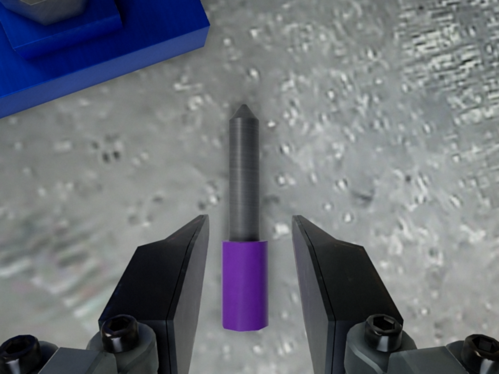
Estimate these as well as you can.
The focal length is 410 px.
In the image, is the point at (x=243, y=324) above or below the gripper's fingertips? below
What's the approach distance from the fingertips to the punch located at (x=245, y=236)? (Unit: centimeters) 2.2
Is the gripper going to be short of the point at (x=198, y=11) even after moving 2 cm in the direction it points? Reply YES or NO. YES
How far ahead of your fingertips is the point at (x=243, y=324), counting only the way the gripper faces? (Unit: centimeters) 0.7
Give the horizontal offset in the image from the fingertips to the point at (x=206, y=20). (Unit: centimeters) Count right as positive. -1.5
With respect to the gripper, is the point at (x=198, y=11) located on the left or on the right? left
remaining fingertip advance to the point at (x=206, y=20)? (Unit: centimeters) 3.7
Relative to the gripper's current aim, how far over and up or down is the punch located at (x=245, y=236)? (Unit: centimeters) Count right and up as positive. (-0.2, -1.5)
